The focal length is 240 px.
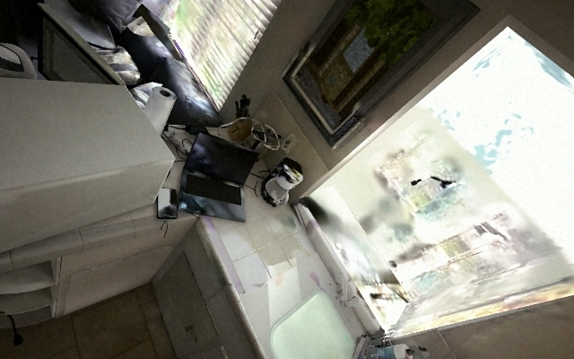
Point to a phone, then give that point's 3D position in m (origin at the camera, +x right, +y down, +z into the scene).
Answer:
(164,199), at (-0.524, 0.086, 1.023)

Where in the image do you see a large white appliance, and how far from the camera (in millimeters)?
[65, 182], 593 millimeters

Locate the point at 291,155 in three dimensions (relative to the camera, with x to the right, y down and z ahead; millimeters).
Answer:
(30, -145, 1464)

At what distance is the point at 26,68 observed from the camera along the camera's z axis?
77.2 cm

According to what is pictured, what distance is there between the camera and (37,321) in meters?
1.188

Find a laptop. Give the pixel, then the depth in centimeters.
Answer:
[206, 196], 115.5 centimeters

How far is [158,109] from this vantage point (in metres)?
1.020

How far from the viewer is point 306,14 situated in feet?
4.307

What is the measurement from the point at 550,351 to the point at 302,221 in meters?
1.082

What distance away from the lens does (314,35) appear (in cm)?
127.2

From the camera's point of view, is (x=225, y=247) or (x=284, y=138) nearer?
(x=225, y=247)

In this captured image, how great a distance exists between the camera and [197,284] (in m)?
1.164

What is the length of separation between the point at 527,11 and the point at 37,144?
1.482m

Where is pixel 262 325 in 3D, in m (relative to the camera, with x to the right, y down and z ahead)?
(-0.100, 0.591, 0.970)

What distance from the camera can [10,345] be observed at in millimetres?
1142

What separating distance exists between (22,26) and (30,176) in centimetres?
203.0

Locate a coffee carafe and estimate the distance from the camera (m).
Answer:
[281,194], 1.359 m

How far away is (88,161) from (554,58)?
1476mm

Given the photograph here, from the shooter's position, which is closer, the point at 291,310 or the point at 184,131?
the point at 291,310

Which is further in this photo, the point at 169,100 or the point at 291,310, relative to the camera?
the point at 291,310

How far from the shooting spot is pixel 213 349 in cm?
111.4
